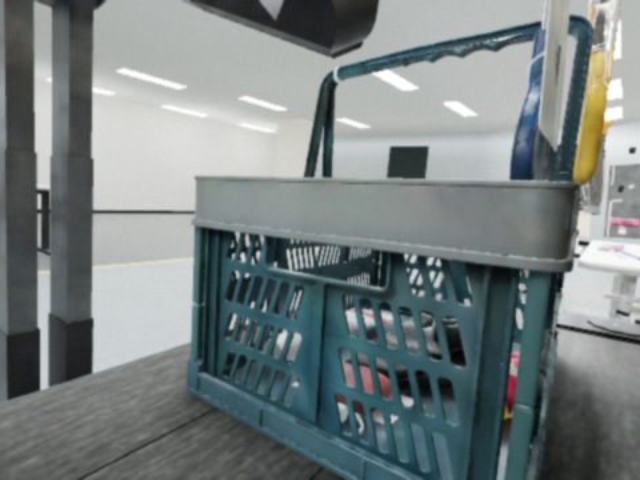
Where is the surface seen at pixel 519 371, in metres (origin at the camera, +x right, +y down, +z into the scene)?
(0.074, 0.049, 0.156)

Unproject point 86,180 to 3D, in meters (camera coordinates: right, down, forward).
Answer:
(-0.430, -0.109, 0.682)

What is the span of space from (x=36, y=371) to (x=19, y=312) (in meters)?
0.115

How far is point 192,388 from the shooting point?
256mm

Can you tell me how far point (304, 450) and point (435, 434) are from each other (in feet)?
0.270

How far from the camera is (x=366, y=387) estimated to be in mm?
245

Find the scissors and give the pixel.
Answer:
[548,64]

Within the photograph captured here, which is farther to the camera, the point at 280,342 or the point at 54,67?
the point at 54,67

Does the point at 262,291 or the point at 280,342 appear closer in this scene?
the point at 262,291

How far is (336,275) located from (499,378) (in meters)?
0.254

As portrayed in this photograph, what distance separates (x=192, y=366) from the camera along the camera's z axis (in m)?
0.254

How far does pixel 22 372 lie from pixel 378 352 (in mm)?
718

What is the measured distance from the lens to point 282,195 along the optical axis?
0.675 feet

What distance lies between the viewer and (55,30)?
0.658 m

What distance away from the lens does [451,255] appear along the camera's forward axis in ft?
0.530

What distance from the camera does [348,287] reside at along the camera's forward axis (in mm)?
192

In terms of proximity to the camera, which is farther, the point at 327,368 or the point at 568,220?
the point at 327,368

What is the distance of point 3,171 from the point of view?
0.580 meters

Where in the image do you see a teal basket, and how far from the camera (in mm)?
(452, 227), 163 mm
